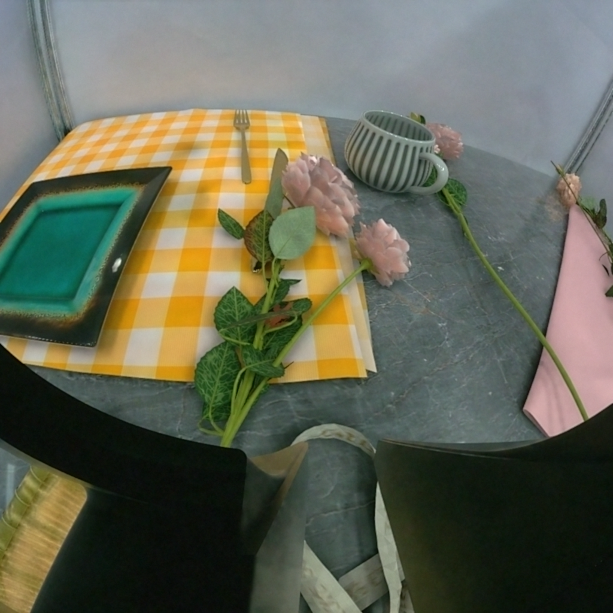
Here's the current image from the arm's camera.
<question>The fork near column 245, row 173 — depth in inches? A rough figure will do.</question>
<answer>12</answer>
<question>Find the depth of the gray striped cup near column 376, row 155. In inches, please. A rough figure will do.</question>
<answer>11</answer>
<question>distance from camera to the green black dish near column 41, row 275 in inches? A rough figure will do.</question>
<answer>8</answer>
<question>Tell me by how much the spot at column 404, row 370 is farther from the camera than the spot at column 207, row 463. In inches, please. A rough figure will do.</question>
<answer>7</answer>
<question>What is the depth value of the spot at column 487, row 425 in inches? A rough figure will do.</question>
<answer>7</answer>
